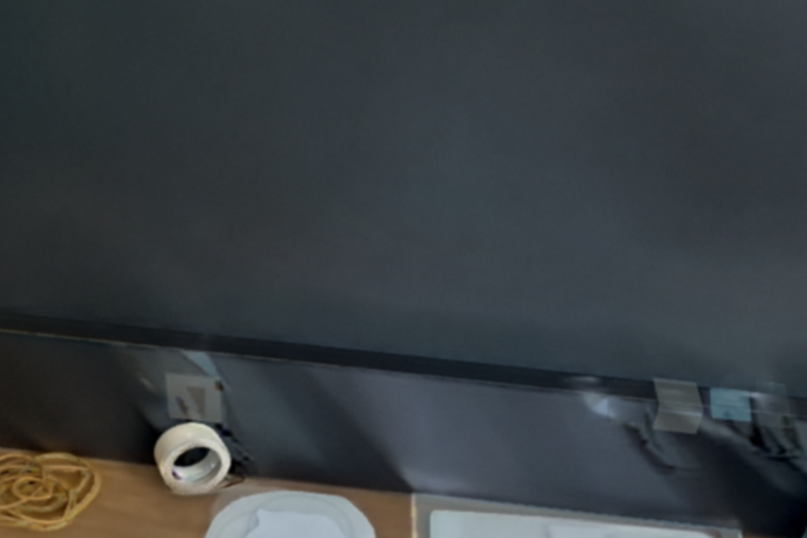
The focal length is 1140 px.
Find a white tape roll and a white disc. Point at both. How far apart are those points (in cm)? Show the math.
White tape roll: at (218, 458), depth ≈ 51.6 cm
White disc: at (298, 535), depth ≈ 49.6 cm
Offset in the image plane ≈ 4.9 cm
Depth offset = 51.6 − 49.6 = 2.0 cm
Distance = √(offset in the image plane² + depth offset²) = √(4.9² + 2.0²) = 5.3 cm
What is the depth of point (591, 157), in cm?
45.2
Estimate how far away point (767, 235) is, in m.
0.46
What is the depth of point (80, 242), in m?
0.51
